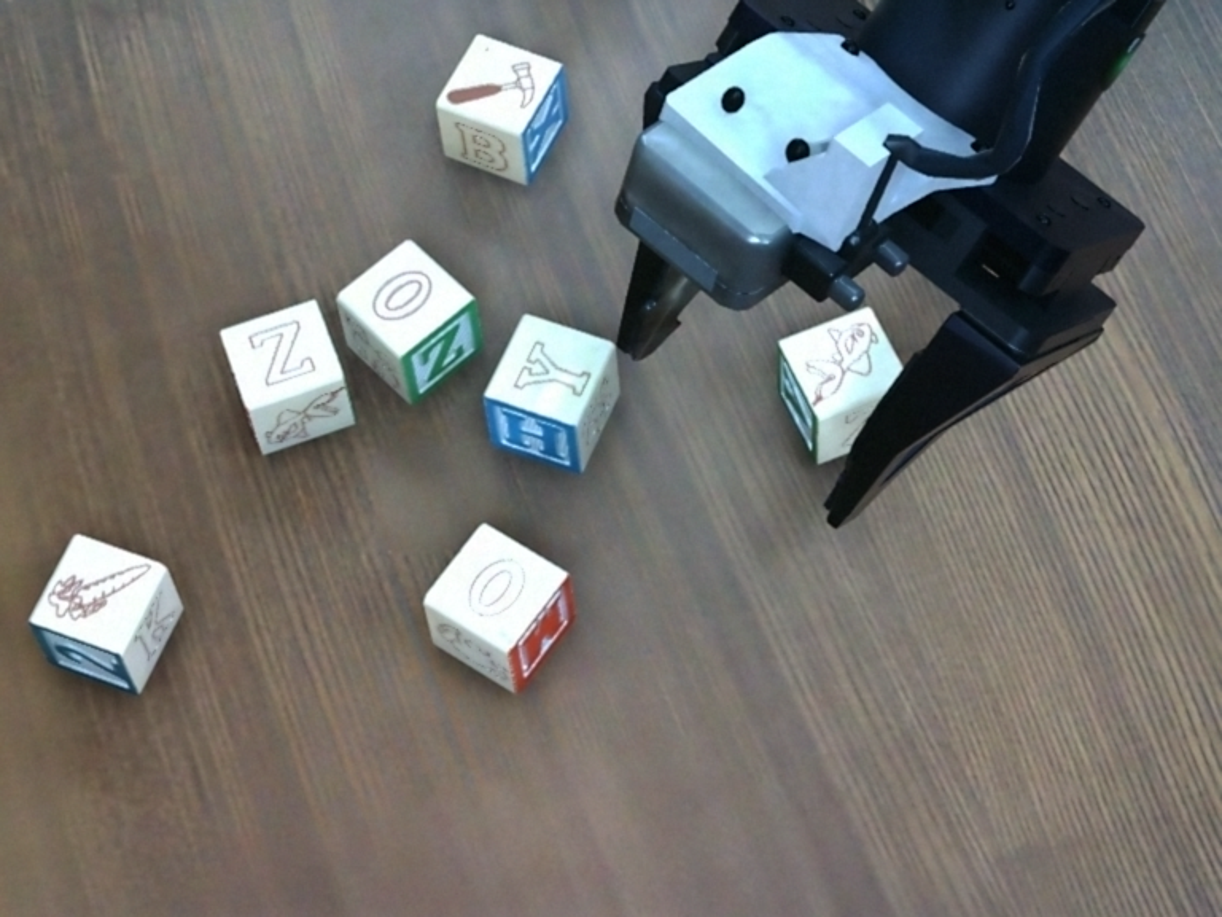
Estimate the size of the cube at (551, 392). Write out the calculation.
True span ~ 4.2 cm
Edge pixels: (530, 458), (573, 329)
Apparent span = sqrt((573 - 530)**2 + (458 - 329)**2) = 136 px
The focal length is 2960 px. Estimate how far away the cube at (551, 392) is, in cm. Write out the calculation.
Distance = focal length * true span / apparent span = 2960 * 4.2 / 136 = 91.4 cm
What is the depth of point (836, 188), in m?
0.633
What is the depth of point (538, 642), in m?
0.842
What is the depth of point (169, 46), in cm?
97.0
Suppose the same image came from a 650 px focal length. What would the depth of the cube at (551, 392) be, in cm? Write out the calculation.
Distance = focal length * true span / apparent span = 650 * 4.2 / 136 = 20.1 cm
